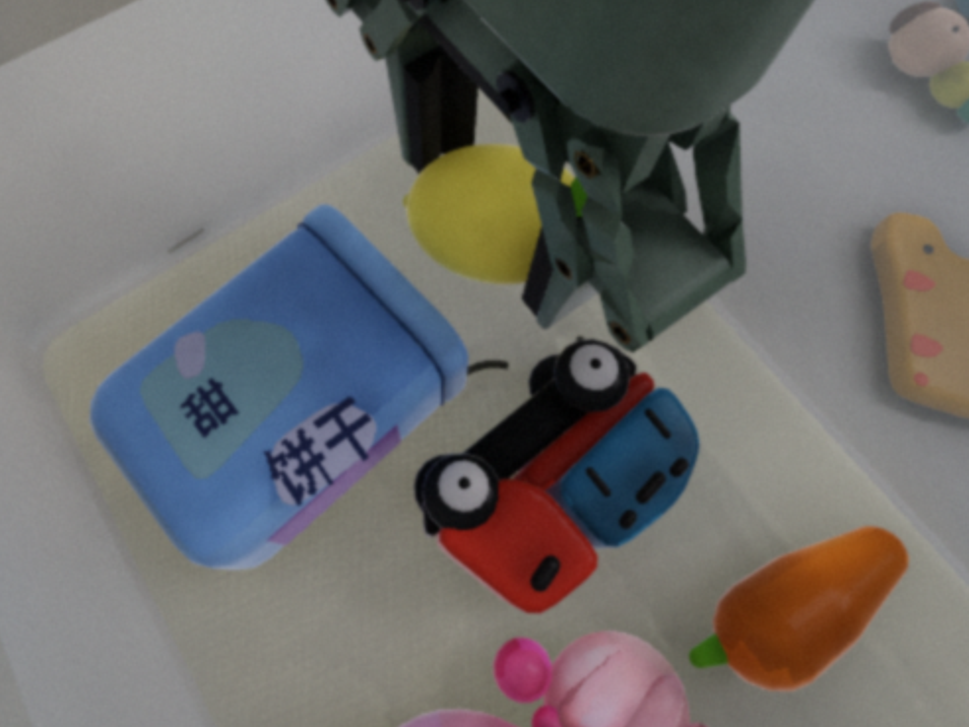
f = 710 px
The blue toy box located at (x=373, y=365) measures 99 mm across.
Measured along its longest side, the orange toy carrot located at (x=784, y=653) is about 65 mm.
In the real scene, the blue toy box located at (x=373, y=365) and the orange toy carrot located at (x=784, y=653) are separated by 143 mm, point to point.
